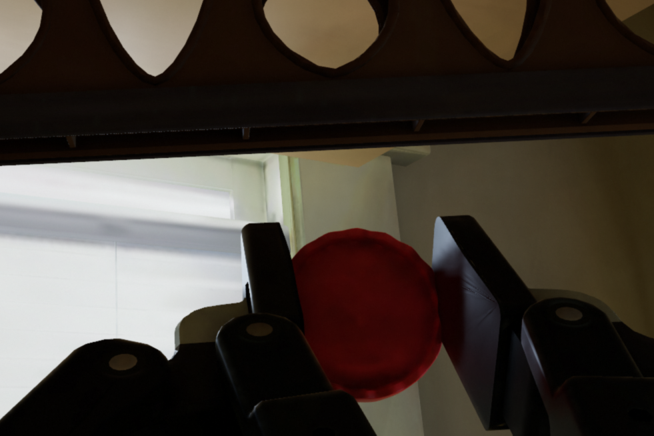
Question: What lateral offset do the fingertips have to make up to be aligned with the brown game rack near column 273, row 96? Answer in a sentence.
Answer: The lateral move that lines the hand up with the brown game rack near column 273, row 96 is 1.4 cm to the left.

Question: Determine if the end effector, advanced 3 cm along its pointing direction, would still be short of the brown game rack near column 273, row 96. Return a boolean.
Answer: false

